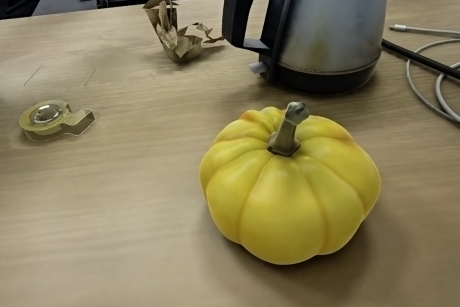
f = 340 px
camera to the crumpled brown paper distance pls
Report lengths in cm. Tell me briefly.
I'd estimate 47.1 centimetres.
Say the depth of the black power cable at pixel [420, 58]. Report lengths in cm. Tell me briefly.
About 42.1 centimetres.
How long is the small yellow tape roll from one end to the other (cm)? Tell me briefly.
That's around 7.7 centimetres.
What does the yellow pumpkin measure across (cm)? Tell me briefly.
Approximately 11.6 centimetres.
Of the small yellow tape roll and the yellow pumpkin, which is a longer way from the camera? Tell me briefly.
I'd go with the small yellow tape roll.
